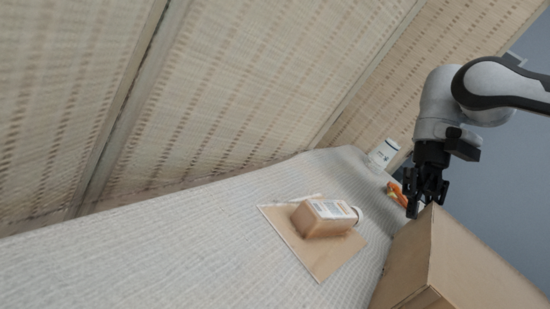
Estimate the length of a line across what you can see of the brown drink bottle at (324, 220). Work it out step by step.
True span ≈ 6.2 cm
Endpoints: (324, 199), (324, 236)
Span in the image = 236 - 199 = 37 px
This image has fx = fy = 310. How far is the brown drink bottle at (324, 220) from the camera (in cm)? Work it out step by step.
Distance from the camera = focal length · true span / span in the image = 310 · 6.2 / 37 = 51.9 cm
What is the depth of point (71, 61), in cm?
33.7
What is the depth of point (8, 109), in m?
0.304
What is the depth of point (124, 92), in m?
0.471
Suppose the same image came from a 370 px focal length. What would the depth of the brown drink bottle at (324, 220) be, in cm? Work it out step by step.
Distance from the camera = focal length · true span / span in the image = 370 · 6.2 / 37 = 62.0 cm
